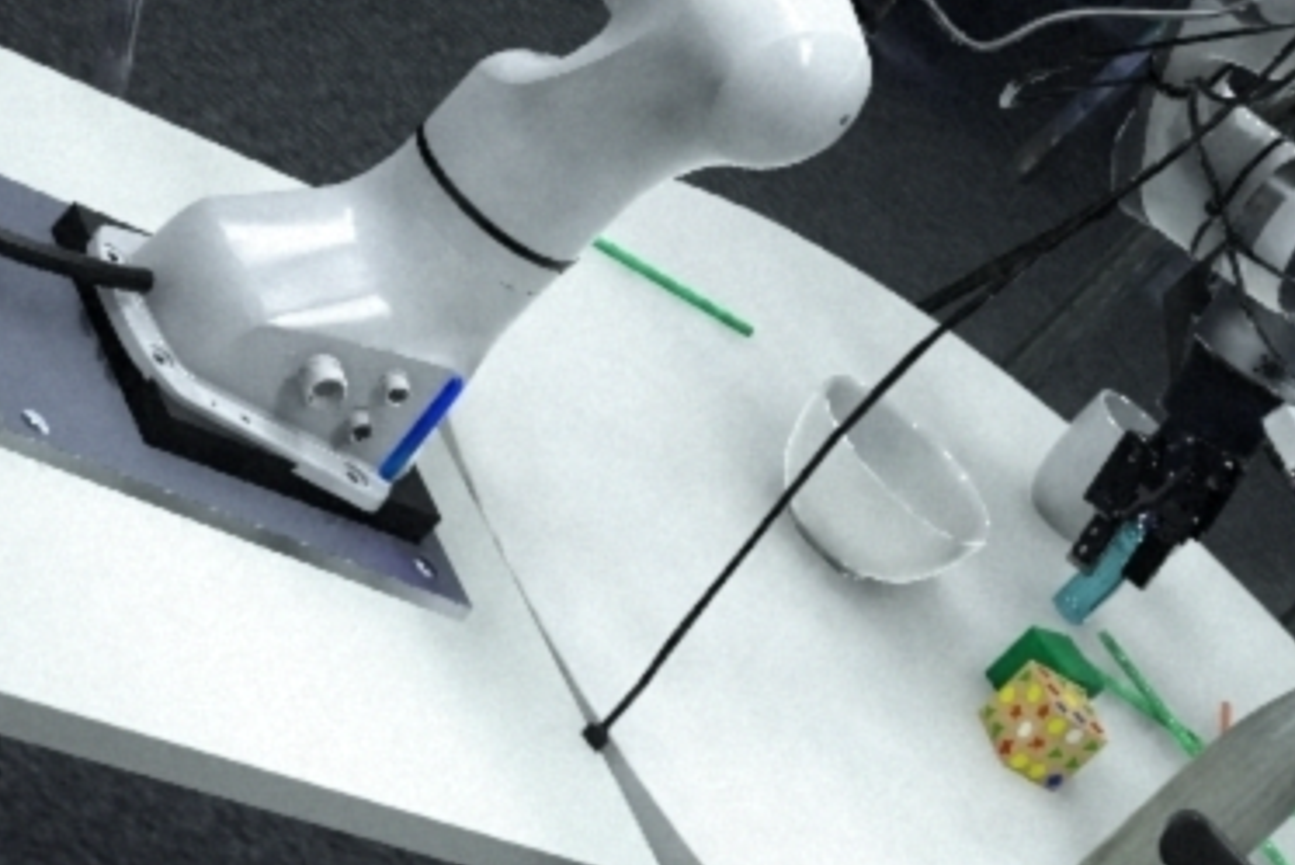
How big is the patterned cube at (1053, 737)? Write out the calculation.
Real span ≈ 7.5 cm
Endpoints: (1003, 687), (1083, 767)
Apparent span = √((1083 − 1003)² + (767 − 687)²) = 113 px
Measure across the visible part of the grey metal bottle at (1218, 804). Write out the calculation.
Real span ≈ 6.8 cm
Endpoints: (1184, 767), (1257, 847)
Apparent span = √((1257 − 1184)² + (847 − 767)²) = 108 px
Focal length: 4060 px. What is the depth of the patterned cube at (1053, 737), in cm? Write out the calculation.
Depth = focal length × real span ÷ apparent span = 4060 × 7.5 ÷ 113 = 269.5 cm
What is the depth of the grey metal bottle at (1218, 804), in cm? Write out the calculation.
Depth = focal length × real span ÷ apparent span = 4060 × 6.8 ÷ 108 = 255.6 cm
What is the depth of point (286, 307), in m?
2.136
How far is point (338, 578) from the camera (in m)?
2.187
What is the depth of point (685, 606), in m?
2.495
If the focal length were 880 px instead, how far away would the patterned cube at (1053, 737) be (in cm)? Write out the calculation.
Depth = focal length × real span ÷ apparent span = 880 × 7.5 ÷ 113 = 58.4 cm
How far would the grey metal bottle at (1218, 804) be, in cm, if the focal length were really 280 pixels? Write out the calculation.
Depth = focal length × real span ÷ apparent span = 280 × 6.8 ÷ 108 = 17.6 cm
